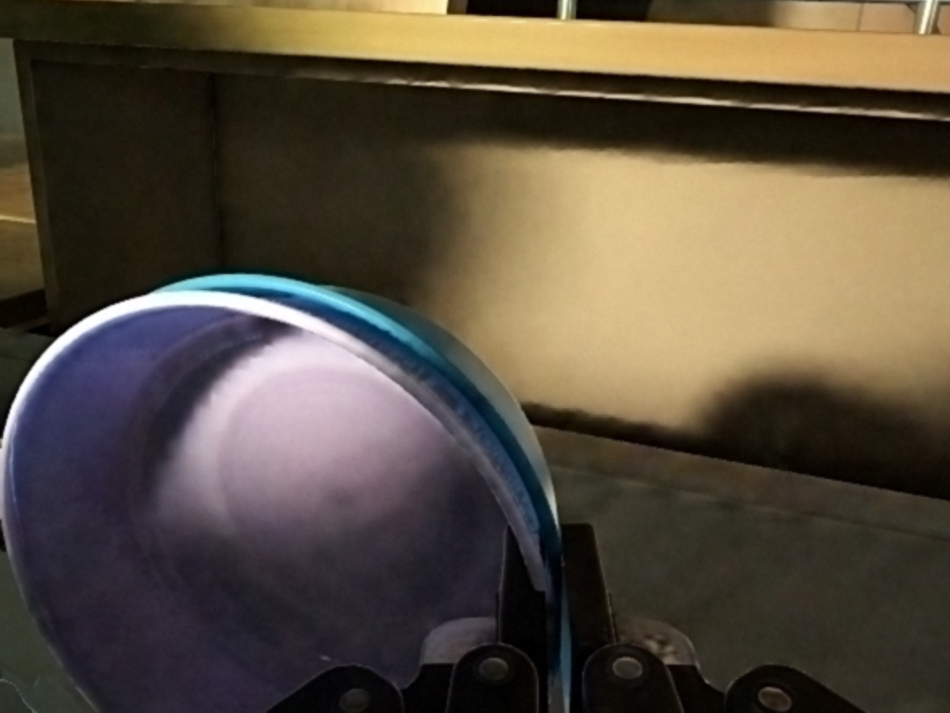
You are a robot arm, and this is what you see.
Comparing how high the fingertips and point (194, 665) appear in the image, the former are higher.
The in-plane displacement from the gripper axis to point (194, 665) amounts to 3.2 in to the left and 1.6 in down.
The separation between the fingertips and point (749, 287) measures 14.6 in.
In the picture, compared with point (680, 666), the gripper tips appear higher.
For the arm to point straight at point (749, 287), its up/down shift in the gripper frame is 1.1 in down.
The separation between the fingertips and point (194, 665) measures 3.6 in.
